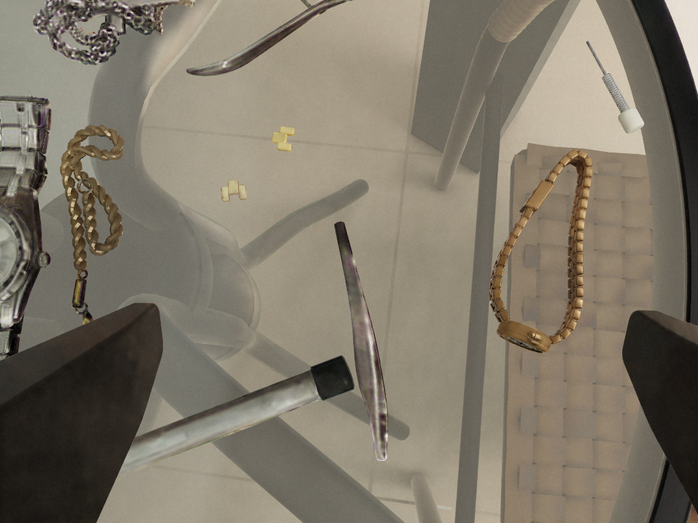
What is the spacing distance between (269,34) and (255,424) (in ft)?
0.551

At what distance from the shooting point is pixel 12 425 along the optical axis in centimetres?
6.9

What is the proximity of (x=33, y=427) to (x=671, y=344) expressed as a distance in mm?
93

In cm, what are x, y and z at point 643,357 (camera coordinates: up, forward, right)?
(-1.7, 10.5, 5.1)

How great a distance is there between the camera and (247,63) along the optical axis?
0.888 feet

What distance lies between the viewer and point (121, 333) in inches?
3.65

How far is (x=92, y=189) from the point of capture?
0.859 ft

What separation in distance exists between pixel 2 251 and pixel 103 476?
0.616 ft

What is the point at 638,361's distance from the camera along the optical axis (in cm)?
10.6

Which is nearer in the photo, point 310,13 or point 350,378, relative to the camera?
point 350,378

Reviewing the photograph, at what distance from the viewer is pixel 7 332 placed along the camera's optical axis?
0.803ft

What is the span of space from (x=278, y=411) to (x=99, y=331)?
0.500 feet

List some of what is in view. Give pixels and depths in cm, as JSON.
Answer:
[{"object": "gold rope bracelet", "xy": [77, 302], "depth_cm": 25.5}, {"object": "white capped metal pin", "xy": [632, 119], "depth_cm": 25.3}, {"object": "tangled silver necklace", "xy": [112, 30], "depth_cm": 27.5}, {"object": "small gold wristwatch", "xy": [542, 189], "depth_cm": 24.1}, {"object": "silver craft knife", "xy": [319, 384], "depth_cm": 23.5}, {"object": "gold link", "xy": [230, 191], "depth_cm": 26.1}]

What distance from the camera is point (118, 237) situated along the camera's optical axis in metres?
0.260

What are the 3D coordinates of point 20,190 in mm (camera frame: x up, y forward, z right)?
(30, 252, -138)

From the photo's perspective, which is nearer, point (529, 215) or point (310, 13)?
point (529, 215)

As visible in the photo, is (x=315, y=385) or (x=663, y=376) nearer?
(x=663, y=376)

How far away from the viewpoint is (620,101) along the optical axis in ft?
0.843
